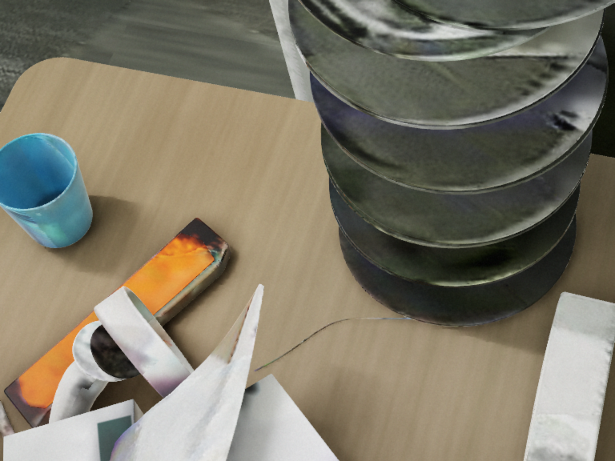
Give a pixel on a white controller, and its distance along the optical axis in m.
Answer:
(137, 344), 0.812 m

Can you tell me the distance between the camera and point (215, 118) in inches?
40.15

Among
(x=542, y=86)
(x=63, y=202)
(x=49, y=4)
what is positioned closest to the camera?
(x=542, y=86)

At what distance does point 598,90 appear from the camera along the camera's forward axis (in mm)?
743

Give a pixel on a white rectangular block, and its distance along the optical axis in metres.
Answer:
(572, 351), 0.812 metres

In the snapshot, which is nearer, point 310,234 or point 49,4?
point 310,234

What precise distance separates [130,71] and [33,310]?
263 millimetres

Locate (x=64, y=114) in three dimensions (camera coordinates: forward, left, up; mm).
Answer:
(1041, 233, 112)

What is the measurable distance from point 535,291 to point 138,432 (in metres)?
0.341

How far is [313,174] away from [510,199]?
9.46 inches

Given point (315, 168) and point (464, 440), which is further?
point (315, 168)

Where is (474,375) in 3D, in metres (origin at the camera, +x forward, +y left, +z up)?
(0.868, -0.133, -0.116)

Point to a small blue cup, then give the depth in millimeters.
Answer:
(31, 181), 966 millimeters

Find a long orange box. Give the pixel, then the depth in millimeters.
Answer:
(178, 287), 916 millimeters

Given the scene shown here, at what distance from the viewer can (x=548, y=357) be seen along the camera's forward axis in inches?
32.02

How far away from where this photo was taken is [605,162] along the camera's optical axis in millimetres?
953

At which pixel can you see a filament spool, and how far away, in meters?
(436, 267), 0.836 meters

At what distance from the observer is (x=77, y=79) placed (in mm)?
1060

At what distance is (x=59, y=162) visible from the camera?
0.953 metres

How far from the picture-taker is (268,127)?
1009 mm

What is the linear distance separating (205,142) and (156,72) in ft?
3.329

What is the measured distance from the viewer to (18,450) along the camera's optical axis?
802 mm
